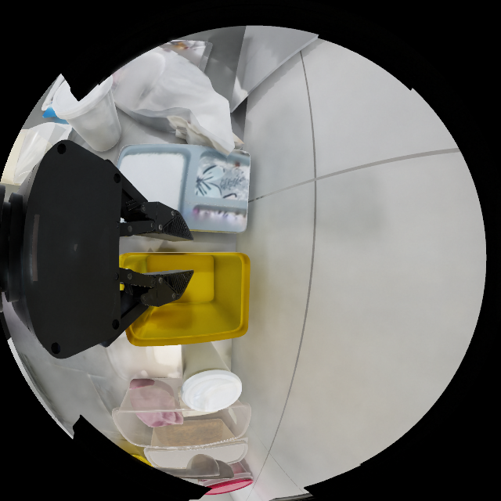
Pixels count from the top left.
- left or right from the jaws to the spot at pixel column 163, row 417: left
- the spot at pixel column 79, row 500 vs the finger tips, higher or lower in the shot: lower
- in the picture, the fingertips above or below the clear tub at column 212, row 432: above
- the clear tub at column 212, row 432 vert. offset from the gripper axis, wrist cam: down by 401 millimetres
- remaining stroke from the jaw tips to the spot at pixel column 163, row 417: 35 millimetres
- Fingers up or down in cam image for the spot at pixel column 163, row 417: down
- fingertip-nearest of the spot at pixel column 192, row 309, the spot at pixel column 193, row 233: the spot at pixel column 193, row 233
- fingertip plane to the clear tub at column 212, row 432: 67 millimetres
